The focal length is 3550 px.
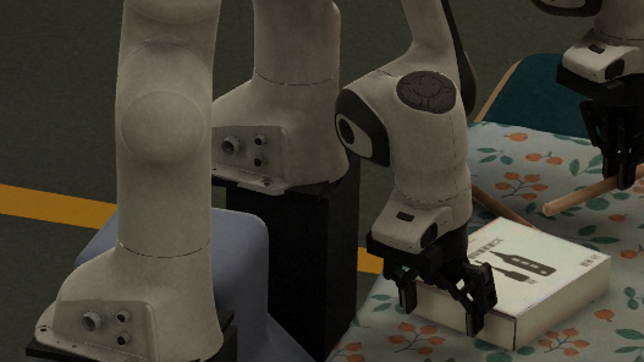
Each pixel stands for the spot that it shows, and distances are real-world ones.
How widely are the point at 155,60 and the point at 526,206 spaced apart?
0.734 m

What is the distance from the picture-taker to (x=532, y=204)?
457.3 cm

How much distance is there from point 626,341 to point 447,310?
216mm

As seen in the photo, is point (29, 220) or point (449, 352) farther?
point (29, 220)

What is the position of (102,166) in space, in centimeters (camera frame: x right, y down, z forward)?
(-39.2, -2.5, 631.6)

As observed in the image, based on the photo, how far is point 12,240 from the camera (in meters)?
6.057

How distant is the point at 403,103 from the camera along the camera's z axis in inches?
159.11

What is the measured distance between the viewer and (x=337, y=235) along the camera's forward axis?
465.3cm

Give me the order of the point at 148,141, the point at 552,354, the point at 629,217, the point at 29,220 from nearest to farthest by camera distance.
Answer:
1. the point at 148,141
2. the point at 552,354
3. the point at 629,217
4. the point at 29,220

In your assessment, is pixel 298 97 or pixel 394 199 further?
pixel 298 97

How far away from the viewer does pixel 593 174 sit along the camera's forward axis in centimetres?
465.5

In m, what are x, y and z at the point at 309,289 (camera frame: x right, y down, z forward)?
(-0.016, 0.142, 4.647)

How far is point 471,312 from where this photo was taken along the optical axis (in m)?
4.191

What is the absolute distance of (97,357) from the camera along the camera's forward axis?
4167 mm

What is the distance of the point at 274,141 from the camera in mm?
4571

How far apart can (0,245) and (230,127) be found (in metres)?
1.518

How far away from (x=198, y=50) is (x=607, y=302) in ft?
2.083
